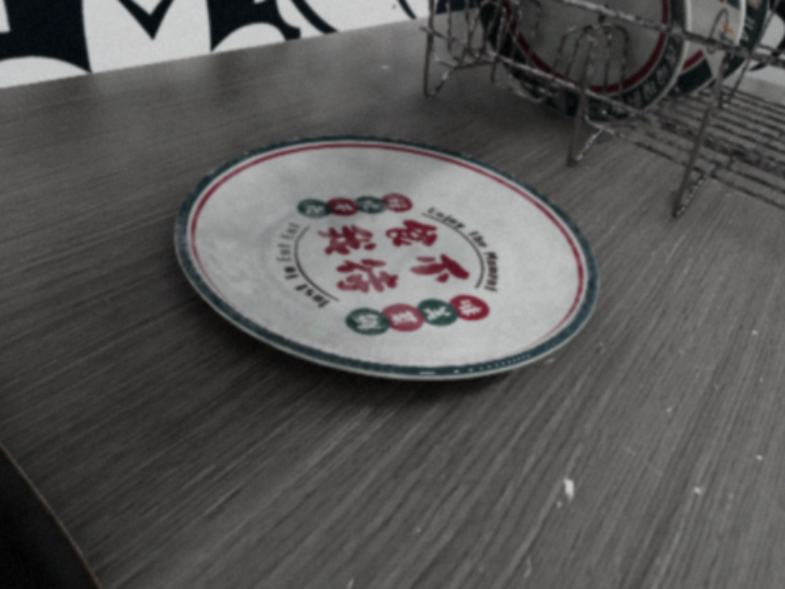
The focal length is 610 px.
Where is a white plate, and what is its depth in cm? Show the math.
Position in the image: (339, 256)
Edge pixels: (177, 215), (596, 299)
Span in pixels = sqrt((596 - 177)**2 + (299 - 215)**2) = 427 px
Physical span ~ 19.4 cm
Distance from the camera = focal length * physical span / span in pixels = 610 * 19.4 / 427 = 27.7 cm
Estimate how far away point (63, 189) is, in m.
0.332
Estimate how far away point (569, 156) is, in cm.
43.0
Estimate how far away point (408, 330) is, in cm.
26.0
